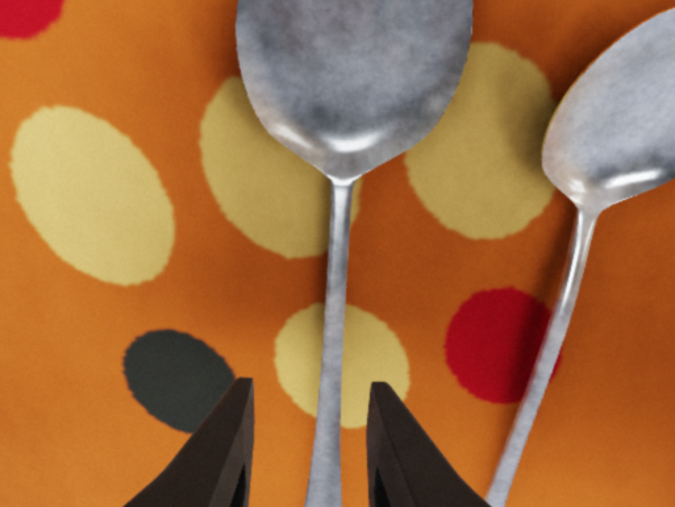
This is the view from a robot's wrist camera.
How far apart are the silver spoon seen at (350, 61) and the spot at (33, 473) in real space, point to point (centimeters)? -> 15.0
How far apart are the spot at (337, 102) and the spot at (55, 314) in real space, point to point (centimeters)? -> 8.7
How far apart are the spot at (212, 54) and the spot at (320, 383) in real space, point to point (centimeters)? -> 8.5
